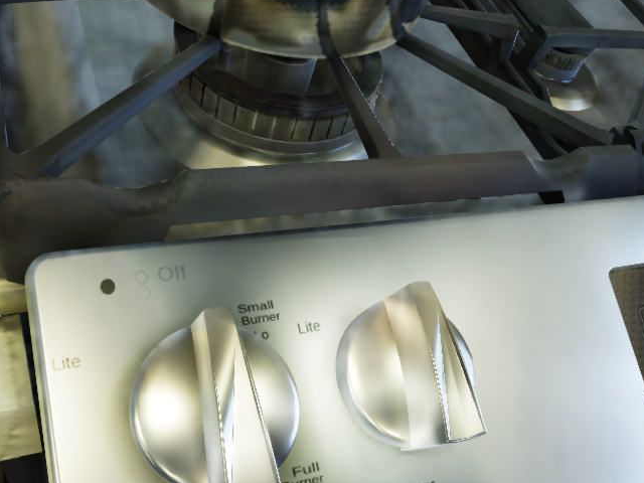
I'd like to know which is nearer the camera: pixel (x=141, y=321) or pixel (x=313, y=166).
pixel (x=141, y=321)
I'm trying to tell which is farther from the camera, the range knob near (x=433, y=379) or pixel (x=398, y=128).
pixel (x=398, y=128)
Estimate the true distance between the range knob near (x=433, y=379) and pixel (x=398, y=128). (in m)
0.239 m
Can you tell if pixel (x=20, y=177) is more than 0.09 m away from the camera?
yes
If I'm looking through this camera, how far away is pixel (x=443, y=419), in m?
0.199 m
